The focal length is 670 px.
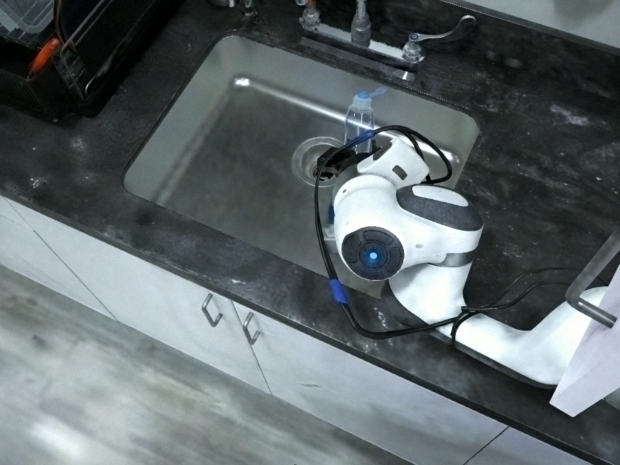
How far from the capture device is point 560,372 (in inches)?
26.85

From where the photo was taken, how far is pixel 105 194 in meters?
1.122

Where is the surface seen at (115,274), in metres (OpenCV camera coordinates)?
(-0.392, 0.085, 1.343)

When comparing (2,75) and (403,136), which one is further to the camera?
(403,136)

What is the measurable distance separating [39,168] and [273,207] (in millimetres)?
420

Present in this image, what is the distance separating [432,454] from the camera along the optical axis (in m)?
1.427

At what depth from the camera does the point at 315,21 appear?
1237mm

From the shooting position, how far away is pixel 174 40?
126.9 centimetres

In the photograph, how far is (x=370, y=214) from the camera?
75.5cm

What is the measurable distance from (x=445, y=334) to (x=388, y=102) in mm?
579

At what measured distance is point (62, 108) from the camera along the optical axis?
113.0 centimetres

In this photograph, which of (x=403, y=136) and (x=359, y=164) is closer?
(x=359, y=164)

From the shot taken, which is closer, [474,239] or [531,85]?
[474,239]

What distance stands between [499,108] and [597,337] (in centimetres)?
78.9

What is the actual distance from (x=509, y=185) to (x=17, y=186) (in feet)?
2.719

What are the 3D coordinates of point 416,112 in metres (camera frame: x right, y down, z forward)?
(0.199, -0.224, 1.240)

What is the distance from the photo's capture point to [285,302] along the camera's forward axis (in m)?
1.021
